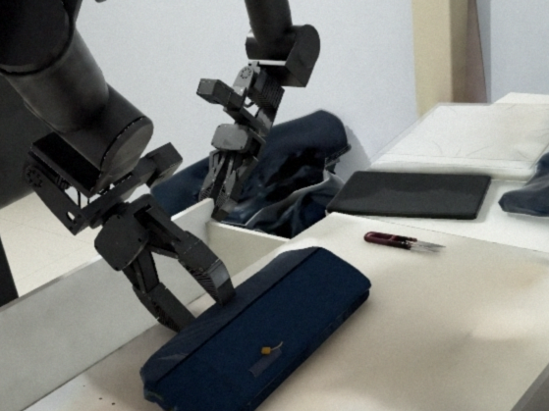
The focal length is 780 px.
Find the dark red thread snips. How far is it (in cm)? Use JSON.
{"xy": [376, 239], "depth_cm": 109.1}
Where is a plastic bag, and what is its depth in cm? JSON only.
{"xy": [488, 125], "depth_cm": 157.8}
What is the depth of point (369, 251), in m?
1.08
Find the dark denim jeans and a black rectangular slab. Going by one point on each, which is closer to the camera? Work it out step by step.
Dark denim jeans: at (192, 365), depth ≈ 77.1 cm
Black rectangular slab: at (411, 187), depth ≈ 136.7 cm
Compare the depths: 77.1 < 136.7
Closer to the camera: dark denim jeans
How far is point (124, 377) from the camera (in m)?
0.88
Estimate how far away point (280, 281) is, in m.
0.90
